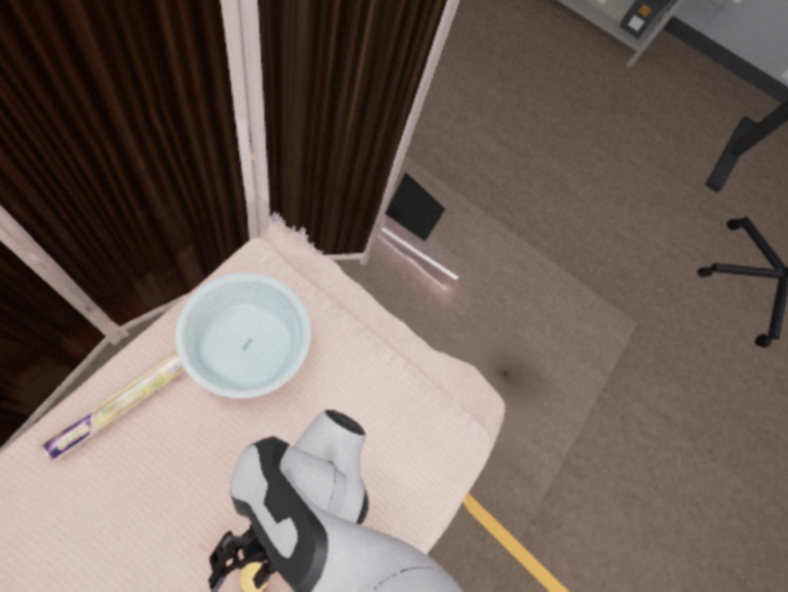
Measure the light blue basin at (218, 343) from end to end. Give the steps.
Physical span: about 25.6 cm
Opposite edges: (175, 335), (310, 335)
Span in the image = 310 - 175 = 135 px
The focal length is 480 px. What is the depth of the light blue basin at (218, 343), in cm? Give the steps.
Depth = focal length * physical span / span in the image = 480 * 25.6 / 135 = 91.0 cm
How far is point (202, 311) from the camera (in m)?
0.970
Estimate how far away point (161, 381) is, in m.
0.929
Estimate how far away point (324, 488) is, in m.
0.592
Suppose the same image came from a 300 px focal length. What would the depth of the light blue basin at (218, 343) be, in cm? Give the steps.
Depth = focal length * physical span / span in the image = 300 * 25.6 / 135 = 56.9 cm
